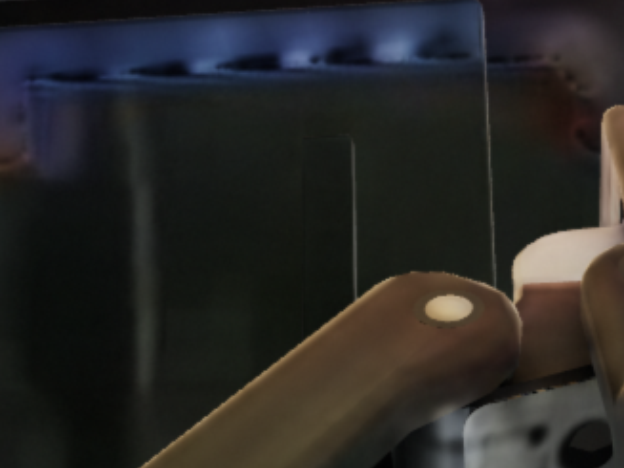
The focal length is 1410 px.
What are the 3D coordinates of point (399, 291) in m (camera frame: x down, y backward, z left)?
(0.005, -0.119, -0.007)

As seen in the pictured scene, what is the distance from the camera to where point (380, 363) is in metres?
0.110

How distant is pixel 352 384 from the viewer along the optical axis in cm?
10.7

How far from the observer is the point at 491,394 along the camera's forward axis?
116 millimetres

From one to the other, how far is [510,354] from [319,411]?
19 millimetres

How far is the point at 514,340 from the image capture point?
11.4 centimetres

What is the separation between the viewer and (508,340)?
114 mm

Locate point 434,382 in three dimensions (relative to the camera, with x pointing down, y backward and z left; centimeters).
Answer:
(1.2, -10.9, -1.0)

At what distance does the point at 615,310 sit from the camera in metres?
0.114

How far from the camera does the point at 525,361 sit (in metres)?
0.120

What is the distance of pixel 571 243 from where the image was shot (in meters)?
0.137

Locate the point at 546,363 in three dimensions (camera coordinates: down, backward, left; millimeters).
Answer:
(11, -119, -20)

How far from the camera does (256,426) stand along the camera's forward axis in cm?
10.3

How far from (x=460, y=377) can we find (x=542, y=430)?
0.49 inches
